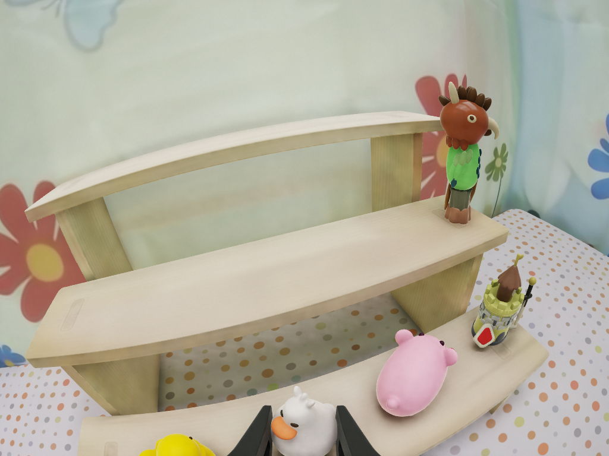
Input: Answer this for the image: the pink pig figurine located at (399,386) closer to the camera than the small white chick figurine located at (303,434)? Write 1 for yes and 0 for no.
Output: 0
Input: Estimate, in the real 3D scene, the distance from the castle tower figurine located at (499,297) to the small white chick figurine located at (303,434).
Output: 12.9cm
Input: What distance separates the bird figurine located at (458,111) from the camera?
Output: 12.9cm
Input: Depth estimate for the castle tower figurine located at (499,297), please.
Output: 13.2cm
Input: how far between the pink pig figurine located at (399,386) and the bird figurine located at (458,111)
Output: 14.2cm
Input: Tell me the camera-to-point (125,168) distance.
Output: 14.7cm
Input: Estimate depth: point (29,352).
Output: 8.9cm
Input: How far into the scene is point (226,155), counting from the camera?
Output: 14.5cm
